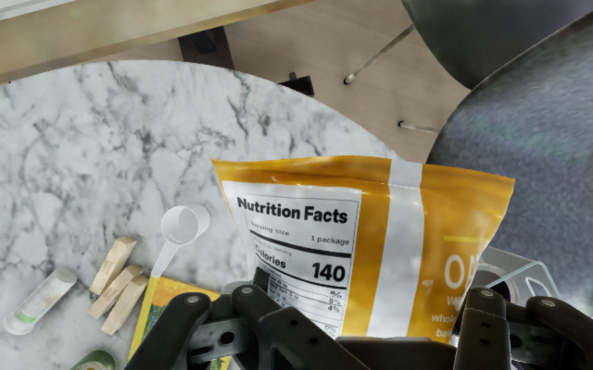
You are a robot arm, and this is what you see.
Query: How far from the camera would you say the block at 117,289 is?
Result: ~37.6 centimeters
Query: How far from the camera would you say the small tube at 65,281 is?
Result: ~37.6 centimeters
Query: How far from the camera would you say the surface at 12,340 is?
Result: ~40.4 centimeters
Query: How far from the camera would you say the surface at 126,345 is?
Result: ~40.4 centimeters
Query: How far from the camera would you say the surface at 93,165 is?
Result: ~39.6 centimeters
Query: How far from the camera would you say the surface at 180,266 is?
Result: ~40.1 centimeters
